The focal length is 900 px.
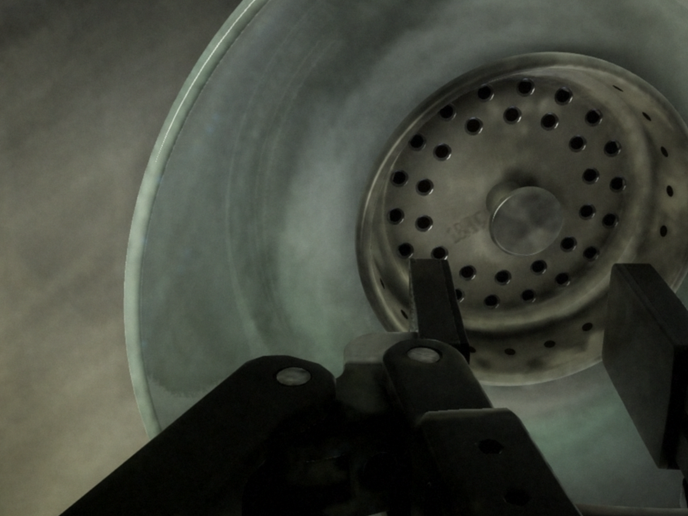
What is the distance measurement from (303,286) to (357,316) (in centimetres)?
1.8

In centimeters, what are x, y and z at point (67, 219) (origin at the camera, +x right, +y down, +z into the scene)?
(-6.8, -0.9, 22.2)

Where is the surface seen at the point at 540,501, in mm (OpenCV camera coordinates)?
(19, 24, 87)

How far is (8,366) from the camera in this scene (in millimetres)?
237

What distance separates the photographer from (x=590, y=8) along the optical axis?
0.21 meters

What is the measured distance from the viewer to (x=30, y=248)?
0.22m

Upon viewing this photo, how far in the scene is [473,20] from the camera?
210mm

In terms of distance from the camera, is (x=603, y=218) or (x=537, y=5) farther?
(x=603, y=218)

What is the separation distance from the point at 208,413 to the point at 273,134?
0.11 metres

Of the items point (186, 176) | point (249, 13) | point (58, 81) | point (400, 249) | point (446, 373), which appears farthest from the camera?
point (400, 249)

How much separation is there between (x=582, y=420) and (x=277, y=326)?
0.09m

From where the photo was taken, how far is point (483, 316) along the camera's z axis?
0.24m

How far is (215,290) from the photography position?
8.40 inches

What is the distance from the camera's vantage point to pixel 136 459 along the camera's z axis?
10.2 cm

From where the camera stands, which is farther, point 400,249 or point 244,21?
point 400,249

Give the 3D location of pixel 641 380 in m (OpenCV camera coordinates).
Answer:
(0.049, 0.020, 0.149)

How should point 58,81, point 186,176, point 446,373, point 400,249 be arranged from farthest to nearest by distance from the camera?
point 400,249 > point 58,81 > point 186,176 > point 446,373

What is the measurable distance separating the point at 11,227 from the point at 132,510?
0.14m

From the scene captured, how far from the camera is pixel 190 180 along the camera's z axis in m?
0.19

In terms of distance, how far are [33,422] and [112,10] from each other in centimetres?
11.3

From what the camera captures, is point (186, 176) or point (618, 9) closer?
point (186, 176)

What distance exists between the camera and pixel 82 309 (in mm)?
233

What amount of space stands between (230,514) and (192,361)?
9.4cm
